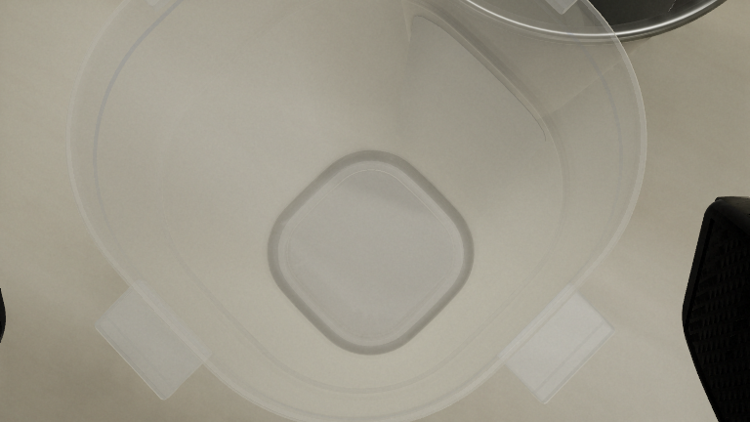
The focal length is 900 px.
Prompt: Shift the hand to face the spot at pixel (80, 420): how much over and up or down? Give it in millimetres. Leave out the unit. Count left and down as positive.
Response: (+88, +130)

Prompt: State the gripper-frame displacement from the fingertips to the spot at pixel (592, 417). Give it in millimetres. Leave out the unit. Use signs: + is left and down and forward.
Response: (-73, +129, +104)

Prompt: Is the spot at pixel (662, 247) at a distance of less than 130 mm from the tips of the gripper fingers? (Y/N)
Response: N

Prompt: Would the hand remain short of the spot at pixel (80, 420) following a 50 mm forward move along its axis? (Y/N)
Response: Y

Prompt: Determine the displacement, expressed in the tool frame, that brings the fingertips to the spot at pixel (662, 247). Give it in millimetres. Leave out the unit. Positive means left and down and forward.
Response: (-98, +87, +137)

